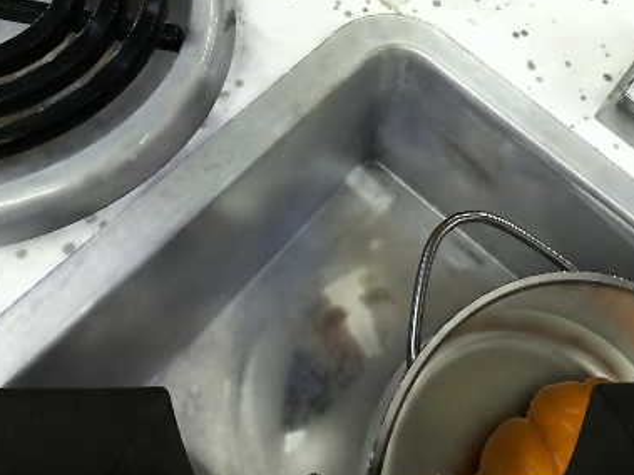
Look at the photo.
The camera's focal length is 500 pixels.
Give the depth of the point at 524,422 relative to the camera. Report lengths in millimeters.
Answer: approx. 183mm
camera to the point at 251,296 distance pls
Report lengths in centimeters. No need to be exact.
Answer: approx. 21cm
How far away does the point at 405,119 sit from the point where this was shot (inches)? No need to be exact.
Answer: approx. 7in
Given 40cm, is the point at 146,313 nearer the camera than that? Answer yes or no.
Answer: yes
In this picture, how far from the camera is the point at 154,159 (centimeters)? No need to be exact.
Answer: approx. 14cm
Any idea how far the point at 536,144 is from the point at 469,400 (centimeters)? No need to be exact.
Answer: approx. 10cm
